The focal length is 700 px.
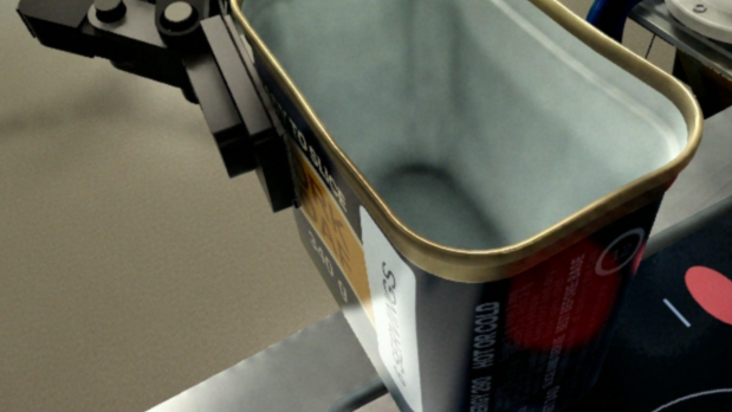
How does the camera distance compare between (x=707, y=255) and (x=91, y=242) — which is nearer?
(x=707, y=255)

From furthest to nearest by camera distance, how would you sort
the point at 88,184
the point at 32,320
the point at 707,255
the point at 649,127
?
the point at 88,184, the point at 32,320, the point at 707,255, the point at 649,127

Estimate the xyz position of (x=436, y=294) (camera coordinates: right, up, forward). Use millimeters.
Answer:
(12, -14, 113)

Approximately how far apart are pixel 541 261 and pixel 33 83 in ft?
4.600

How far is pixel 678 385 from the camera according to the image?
19.8 centimetres

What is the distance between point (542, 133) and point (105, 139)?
1.113m

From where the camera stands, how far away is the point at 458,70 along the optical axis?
0.187 meters

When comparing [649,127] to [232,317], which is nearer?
[649,127]

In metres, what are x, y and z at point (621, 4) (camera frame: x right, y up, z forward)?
(0.187, 0.148, 0.510)

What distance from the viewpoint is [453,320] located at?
117 mm

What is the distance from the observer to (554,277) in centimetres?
11.6

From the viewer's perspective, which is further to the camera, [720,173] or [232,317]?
[232,317]

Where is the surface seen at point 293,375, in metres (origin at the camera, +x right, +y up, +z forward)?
(-0.024, -0.056, 0.228)

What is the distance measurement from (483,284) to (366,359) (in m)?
0.126

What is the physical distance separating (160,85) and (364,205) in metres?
1.196

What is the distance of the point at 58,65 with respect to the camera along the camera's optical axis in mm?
1349

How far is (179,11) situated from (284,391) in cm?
12.2

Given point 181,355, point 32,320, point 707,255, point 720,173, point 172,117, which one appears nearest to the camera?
point 707,255

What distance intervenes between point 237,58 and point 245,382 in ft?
0.381

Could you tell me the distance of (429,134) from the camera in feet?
0.704

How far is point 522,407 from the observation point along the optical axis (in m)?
0.152

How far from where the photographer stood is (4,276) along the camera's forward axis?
38.90 inches

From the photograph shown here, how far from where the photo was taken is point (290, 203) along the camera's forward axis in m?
0.173
